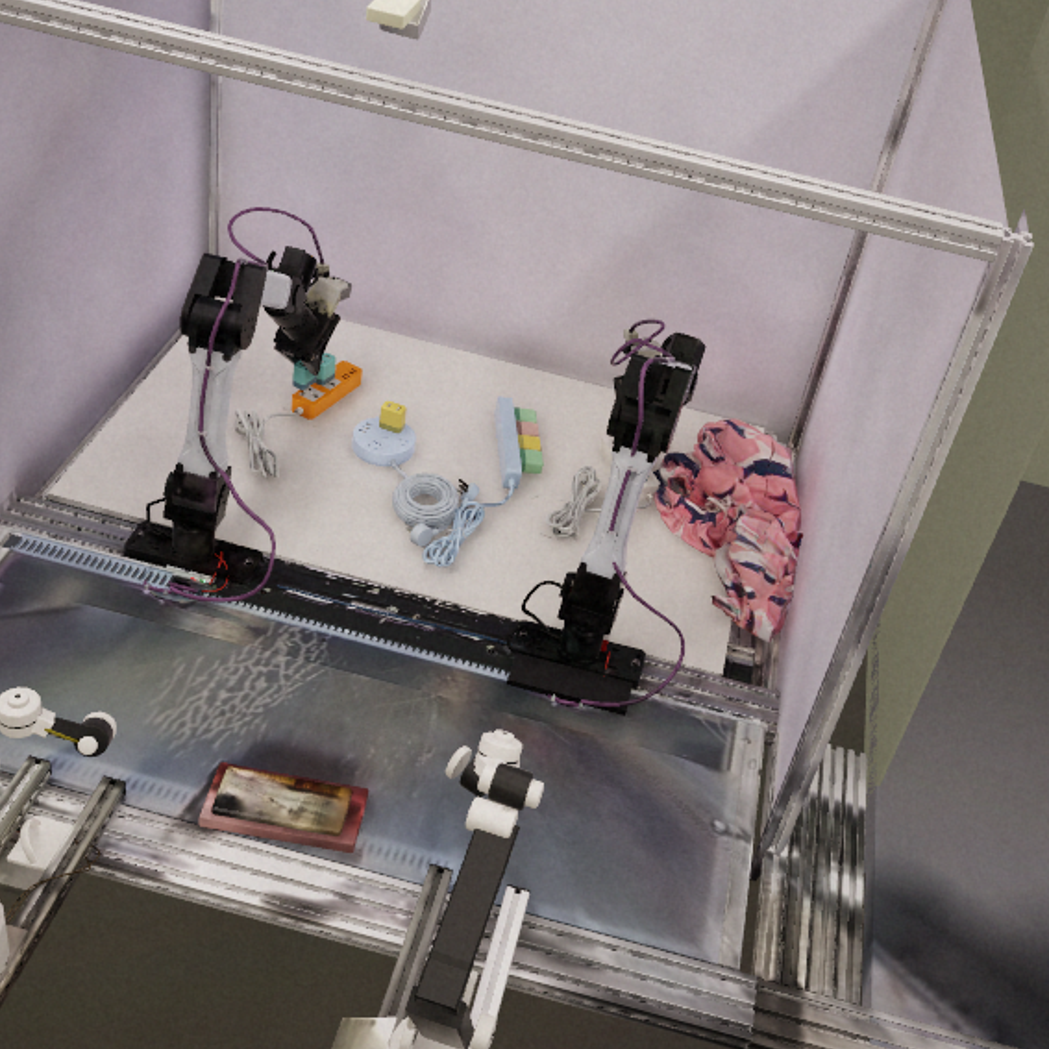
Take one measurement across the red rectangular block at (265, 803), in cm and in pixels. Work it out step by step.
True size ≈ 20.0 cm
Endpoints: (207, 793), (362, 821)
Size in the image = √((362 - 207)² + (821 - 793)²) = 158 px
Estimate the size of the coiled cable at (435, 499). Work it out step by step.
True size ≈ 10.7 cm
Endpoints: (401, 519), (456, 488)
Size in the image = √((456 - 401)² + (519 - 488)²) = 63 px
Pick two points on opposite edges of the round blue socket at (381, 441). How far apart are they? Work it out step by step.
True size ≈ 10.9 cm
Endpoints: (353, 435), (414, 450)
Size in the image = √((414 - 353)² + (450 - 435)²) = 63 px
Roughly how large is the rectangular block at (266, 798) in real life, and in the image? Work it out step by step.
True size ≈ 16.6 cm
Endpoints: (218, 790), (347, 813)
Size in the image = √((347 - 218)² + (813 - 790)²) = 131 px
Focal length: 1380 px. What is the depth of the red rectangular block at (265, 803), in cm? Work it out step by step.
Distance = focal length × true size / size in the image = 1380 × 20.0 / 158 = 174.7 cm
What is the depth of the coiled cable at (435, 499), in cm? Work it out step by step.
Distance = focal length × true size / size in the image = 1380 × 10.7 / 63 = 234.4 cm
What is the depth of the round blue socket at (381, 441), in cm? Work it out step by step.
Distance = focal length × true size / size in the image = 1380 × 10.9 / 63 = 238.8 cm
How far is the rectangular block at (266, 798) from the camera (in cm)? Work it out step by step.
Distance = focal length × true size / size in the image = 1380 × 16.6 / 131 = 174.9 cm
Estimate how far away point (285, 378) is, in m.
2.547
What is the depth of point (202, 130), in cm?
253.1
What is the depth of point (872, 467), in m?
1.800
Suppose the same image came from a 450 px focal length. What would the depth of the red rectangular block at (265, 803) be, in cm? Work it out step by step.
Distance = focal length × true size / size in the image = 450 × 20.0 / 158 = 57.0 cm
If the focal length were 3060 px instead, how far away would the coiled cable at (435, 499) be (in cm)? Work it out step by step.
Distance = focal length × true size / size in the image = 3060 × 10.7 / 63 = 519.7 cm
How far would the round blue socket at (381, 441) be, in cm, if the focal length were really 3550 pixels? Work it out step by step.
Distance = focal length × true size / size in the image = 3550 × 10.9 / 63 = 614.2 cm
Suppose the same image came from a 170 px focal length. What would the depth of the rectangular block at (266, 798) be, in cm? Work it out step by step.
Distance = focal length × true size / size in the image = 170 × 16.6 / 131 = 21.5 cm
